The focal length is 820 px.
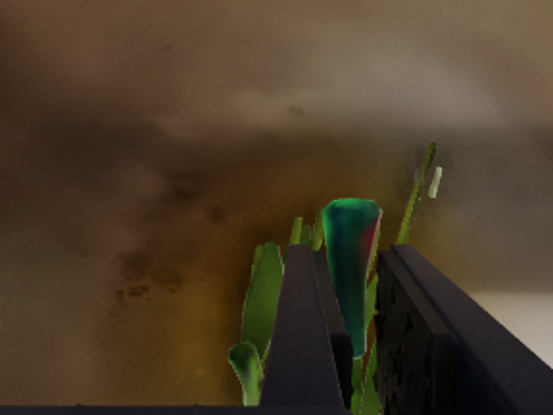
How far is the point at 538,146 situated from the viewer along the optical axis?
226 millimetres

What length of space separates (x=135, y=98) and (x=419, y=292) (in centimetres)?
10.2

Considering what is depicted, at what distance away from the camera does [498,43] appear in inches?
8.23

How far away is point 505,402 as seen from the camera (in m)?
0.070

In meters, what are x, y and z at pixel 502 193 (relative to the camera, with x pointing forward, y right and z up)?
(0.234, 0.064, 0.004)

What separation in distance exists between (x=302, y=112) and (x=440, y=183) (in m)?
0.048

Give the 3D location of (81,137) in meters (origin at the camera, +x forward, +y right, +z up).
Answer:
(0.186, -0.045, 0.016)

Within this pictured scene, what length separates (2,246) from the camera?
0.185m

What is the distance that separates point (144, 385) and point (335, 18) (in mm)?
109

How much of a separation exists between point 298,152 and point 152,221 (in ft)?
0.141

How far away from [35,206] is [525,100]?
0.424 ft

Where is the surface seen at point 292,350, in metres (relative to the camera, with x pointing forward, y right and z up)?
(0.083, 0.002, -0.014)

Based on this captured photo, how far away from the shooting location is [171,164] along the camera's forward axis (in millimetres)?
206

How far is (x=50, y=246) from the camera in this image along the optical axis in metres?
0.195

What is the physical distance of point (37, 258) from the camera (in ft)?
0.635

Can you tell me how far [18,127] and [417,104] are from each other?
0.343 ft

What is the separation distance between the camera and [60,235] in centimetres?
19.6

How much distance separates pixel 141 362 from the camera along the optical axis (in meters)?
0.221
